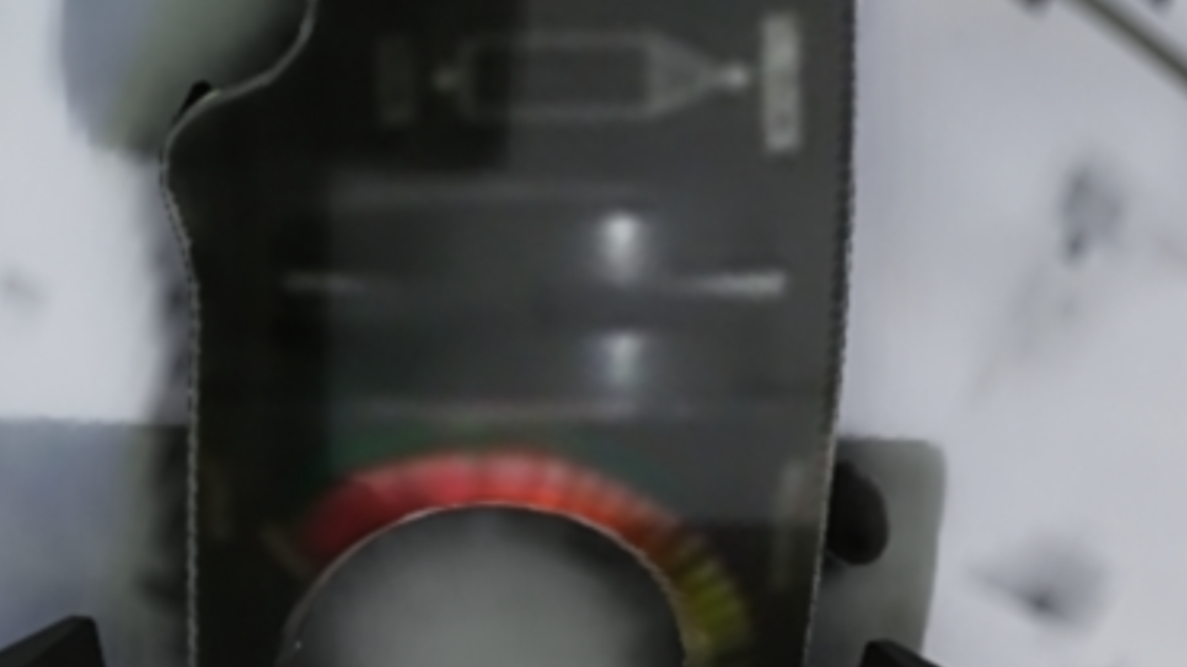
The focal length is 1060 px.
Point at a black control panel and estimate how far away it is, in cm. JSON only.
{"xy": [668, 78], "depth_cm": 9.3}
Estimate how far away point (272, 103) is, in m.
0.094
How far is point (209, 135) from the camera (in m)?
0.095
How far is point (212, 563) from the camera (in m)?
0.105
